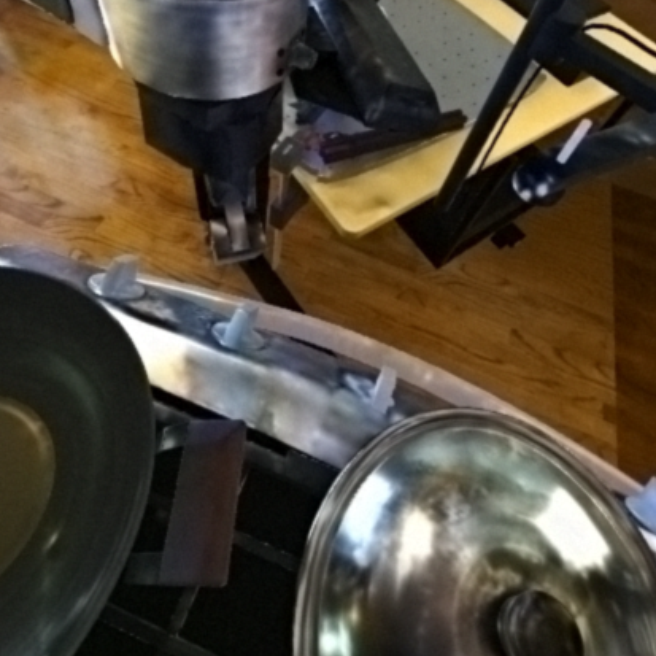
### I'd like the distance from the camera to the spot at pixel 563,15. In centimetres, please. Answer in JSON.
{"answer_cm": 39.9}

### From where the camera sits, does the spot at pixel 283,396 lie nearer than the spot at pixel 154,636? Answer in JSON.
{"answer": false}

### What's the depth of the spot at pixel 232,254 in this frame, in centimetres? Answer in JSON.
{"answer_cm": 25.7}

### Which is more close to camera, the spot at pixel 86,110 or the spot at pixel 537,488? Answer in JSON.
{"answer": "spot at pixel 537,488"}

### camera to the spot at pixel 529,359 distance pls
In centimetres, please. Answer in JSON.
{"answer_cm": 153.6}

